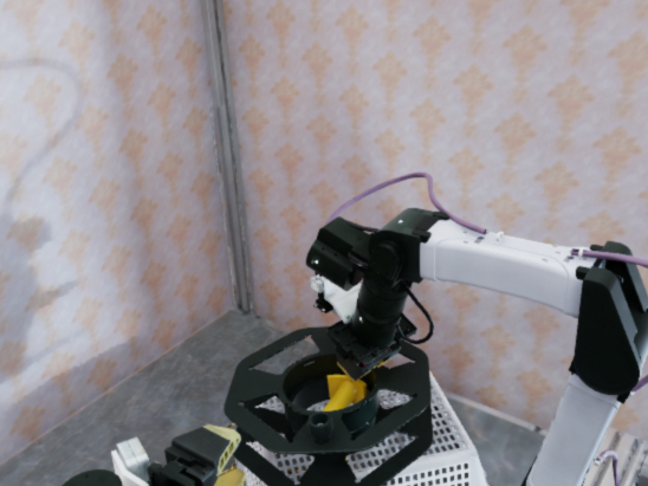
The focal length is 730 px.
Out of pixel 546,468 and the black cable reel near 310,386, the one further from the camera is the black cable reel near 310,386.
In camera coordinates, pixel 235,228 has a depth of 1459 millimetres.
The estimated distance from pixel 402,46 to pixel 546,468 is 631 millimetres.
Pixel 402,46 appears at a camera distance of 1090 millimetres.
